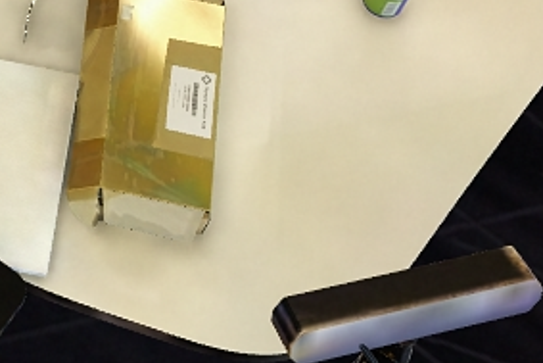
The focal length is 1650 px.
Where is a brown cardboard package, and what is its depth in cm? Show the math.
Pixel: (175, 33)
Edges: (79, 92), (218, 107)
Size in the image = √((218 − 79)² + (107 − 92)²) = 140 px
True size ≈ 14.9 cm
Distance from the camera = focal length × true size / size in the image = 1650 × 14.9 / 140 = 175.6 cm
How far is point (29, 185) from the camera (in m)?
1.743
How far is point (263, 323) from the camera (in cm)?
170.7
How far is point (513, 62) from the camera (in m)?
1.874
